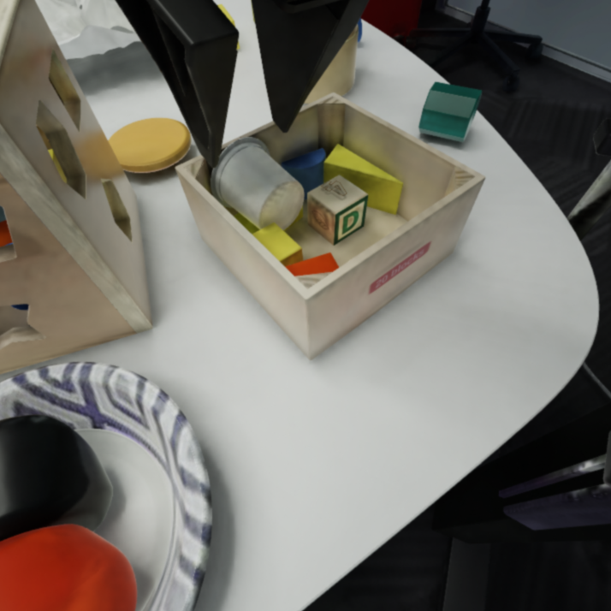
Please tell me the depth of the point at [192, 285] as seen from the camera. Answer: 25.0 centimetres
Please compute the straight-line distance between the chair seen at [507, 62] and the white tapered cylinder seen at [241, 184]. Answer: 199.2 centimetres
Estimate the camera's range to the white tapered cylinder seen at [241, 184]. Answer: 22.5 centimetres
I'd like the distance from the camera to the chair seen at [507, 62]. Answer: 166.0 centimetres
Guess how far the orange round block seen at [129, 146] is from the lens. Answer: 31.5 centimetres
